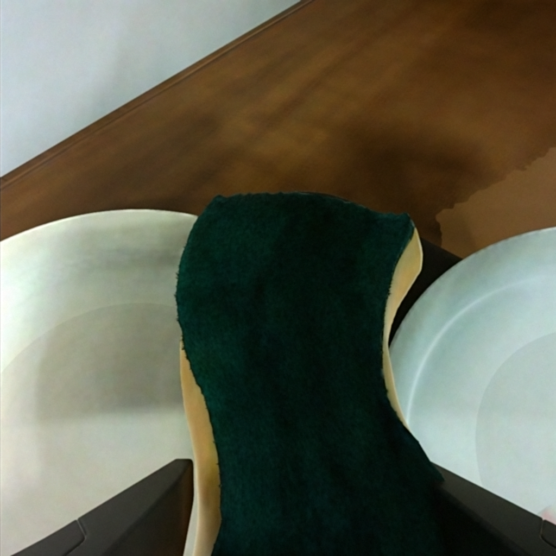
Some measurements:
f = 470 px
Query: Need depth of the spot at pixel 532,324 from the camera.
A: 103mm
B: 194mm
Result: B
Query: What is the Euclidean distance between the spot at pixel 240,300 and the spot at pixel 81,54?
A: 185mm
B: 267mm
Result: B
Query: dist the spot at pixel 297,503 to the spot at pixel 515,267?
A: 1186mm
B: 155mm
C: 602mm
D: 306mm
Result: B
Query: distance the spot at pixel 73,466 and the spot at pixel 352,419
A: 118mm
B: 66mm
C: 211mm
Result: A
Query: please estimate depth for the spot at pixel 81,54
A: 304mm
B: 640mm
Result: A
